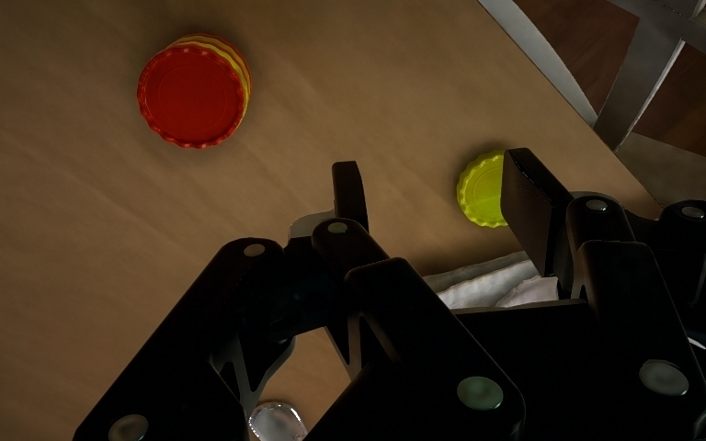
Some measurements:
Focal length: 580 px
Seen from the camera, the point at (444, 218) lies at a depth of 0.241 metres.
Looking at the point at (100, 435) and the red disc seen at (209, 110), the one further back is the red disc seen at (209, 110).
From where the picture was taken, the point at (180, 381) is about 0.087 metres away.
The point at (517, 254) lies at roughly 0.247 metres from the camera.
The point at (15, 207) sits 0.220 metres from the camera.
